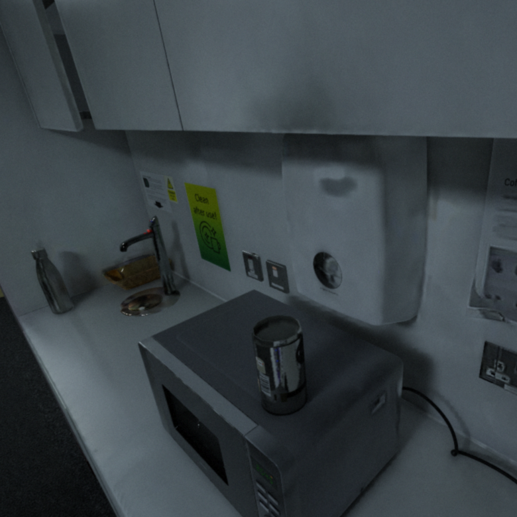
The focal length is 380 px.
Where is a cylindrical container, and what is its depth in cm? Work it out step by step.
Pixel: (272, 344)
Endpoints: (275, 315), (283, 415)
Span in pixels = sqrt((283 - 275)^2 + (415 - 315)^2) = 100 px
Real span ≈ 14.7 cm
Depth = focal length * real span / span in pixels = 380 * 14.7 / 100 = 55.9 cm
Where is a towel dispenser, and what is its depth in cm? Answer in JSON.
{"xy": [373, 204], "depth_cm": 59.1}
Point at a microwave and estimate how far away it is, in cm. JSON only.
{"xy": [240, 439], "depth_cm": 54.3}
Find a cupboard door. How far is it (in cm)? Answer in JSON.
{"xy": [114, 2], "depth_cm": 62.4}
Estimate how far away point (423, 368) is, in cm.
82.1
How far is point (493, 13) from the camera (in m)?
0.26
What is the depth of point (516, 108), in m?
0.27
